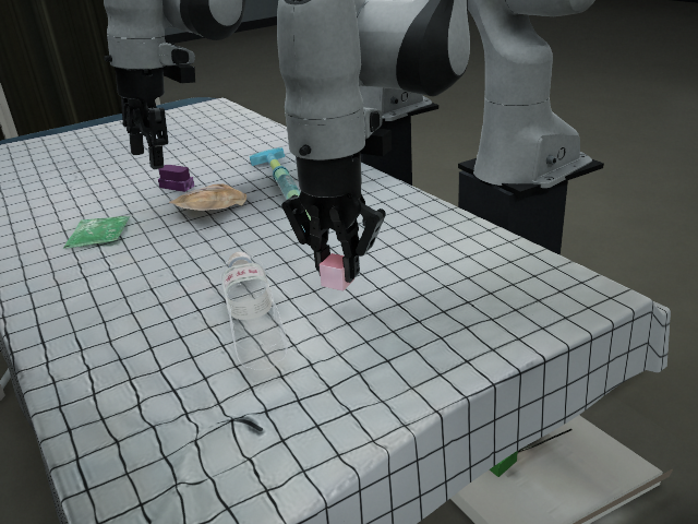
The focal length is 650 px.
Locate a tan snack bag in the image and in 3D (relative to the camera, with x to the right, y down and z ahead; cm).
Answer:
(229, 197), at (-20.9, -11.4, 114.8)

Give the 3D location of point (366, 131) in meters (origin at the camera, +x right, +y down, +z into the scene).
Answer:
(0.021, -0.149, 0.747)

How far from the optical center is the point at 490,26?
107.1 cm

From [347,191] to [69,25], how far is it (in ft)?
5.16

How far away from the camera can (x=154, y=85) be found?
106.2 cm

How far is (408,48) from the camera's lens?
2.254ft

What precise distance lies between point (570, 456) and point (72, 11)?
1812 mm

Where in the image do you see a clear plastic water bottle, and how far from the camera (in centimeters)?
(254, 305), 77.3 centimeters

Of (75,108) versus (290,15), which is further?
(75,108)

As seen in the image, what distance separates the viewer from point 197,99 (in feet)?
5.95

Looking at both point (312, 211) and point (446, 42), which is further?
point (312, 211)

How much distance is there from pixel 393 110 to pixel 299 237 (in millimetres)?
814

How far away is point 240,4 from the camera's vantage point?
3.361 feet

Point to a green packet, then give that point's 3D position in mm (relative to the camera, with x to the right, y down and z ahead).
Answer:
(106, 229), at (-408, -54, 1100)

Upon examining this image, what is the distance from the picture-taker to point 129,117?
1.11 m

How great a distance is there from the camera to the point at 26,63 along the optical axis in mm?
1874

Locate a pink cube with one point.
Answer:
[328, 273]

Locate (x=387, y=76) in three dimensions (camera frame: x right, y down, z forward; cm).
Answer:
(4.3, -20.5, 72.5)

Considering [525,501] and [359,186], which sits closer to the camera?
[359,186]

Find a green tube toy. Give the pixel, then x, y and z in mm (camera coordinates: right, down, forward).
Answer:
[286, 182], at (-112, -141, 1171)

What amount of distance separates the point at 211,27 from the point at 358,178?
42.9cm

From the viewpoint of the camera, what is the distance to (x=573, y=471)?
1362mm
